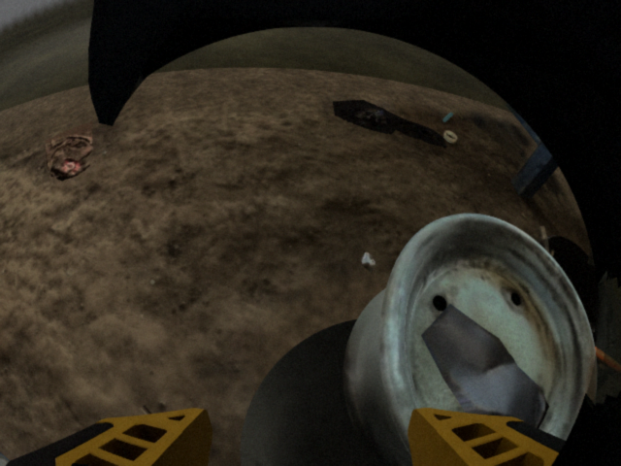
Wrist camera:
> What's the distance between pixel (576, 388) and pixel (402, 255)?
[A] 37.4 centimetres
[B] 18.6 centimetres
B
> The brown rag at (65, 155) is how far from the camera?
[A] 54.9 centimetres
[B] 33.7 centimetres
A
> What distance is pixel (221, 2) from the camera at?
1.3 centimetres.
> Does pixel (365, 366) fall at a range of less than 8 centimetres from the camera?
[A] No
[B] Yes
A
